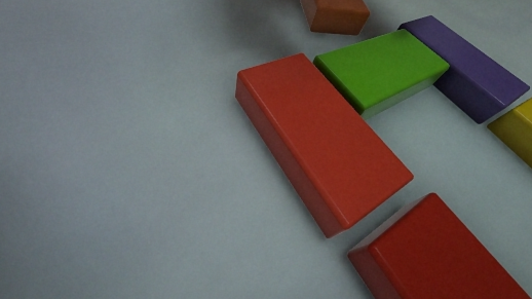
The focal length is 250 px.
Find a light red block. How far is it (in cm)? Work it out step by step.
Position in the image: (347, 149)
Endpoints: (260, 64), (373, 210)
Apparent size = sqrt((373 - 260)**2 + (210 - 64)**2) = 185 px
True size ~ 5.9 cm
Depth = focal length * true size / apparent size = 250 * 5.9 / 185 = 8.0 cm
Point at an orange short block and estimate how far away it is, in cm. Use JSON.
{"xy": [345, 6], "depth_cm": 12.8}
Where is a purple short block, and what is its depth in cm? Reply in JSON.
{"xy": [481, 102], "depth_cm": 11.2}
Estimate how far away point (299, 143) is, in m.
0.074
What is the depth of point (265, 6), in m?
0.143
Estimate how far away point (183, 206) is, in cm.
7.3
